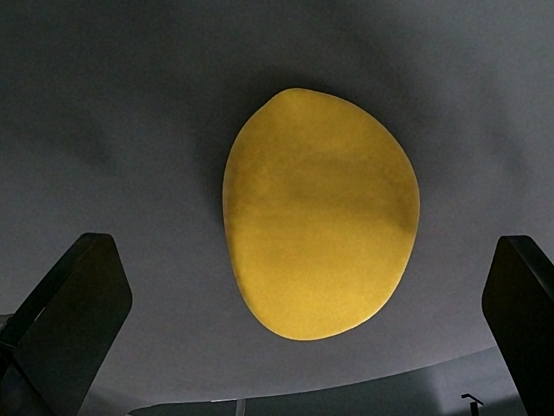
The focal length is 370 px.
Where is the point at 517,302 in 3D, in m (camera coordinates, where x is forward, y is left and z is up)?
(0.060, -0.046, -0.019)

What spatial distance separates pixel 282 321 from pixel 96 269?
53 millimetres

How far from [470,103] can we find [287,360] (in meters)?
0.206

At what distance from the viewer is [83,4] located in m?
0.080

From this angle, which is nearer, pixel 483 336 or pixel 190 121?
pixel 190 121

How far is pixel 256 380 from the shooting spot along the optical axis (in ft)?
0.924

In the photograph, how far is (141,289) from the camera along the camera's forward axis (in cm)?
18.4

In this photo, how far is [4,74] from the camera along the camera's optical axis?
0.096 metres

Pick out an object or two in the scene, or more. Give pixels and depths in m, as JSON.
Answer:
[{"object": "yellow lemon", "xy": [301, 162], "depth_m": 0.072}]

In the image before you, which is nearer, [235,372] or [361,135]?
[361,135]

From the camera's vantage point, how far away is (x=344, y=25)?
81 millimetres

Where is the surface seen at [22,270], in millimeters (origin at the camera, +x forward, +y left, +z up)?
(190, 157, -38)

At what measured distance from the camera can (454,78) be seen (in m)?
0.087

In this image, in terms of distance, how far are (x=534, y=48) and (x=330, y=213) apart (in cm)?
7.1

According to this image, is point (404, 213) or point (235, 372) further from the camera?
point (235, 372)

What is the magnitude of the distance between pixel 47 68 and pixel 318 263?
9.9 cm

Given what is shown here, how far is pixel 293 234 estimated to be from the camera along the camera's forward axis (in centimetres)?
8.4

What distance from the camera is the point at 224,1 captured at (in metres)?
0.080
